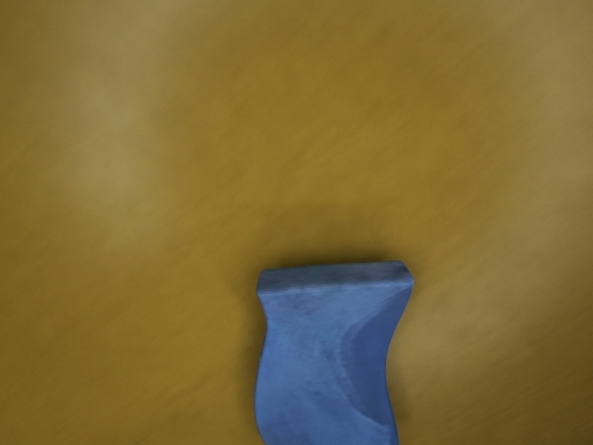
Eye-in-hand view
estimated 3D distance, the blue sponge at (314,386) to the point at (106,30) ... 16.9 centimeters
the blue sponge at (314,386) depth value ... 15.6 centimeters
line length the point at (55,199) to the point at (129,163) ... 3.7 centimeters
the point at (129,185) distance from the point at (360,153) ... 9.8 centimeters
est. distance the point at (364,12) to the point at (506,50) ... 5.6 centimeters
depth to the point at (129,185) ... 14.6 centimeters
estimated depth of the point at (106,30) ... 12.8 centimeters
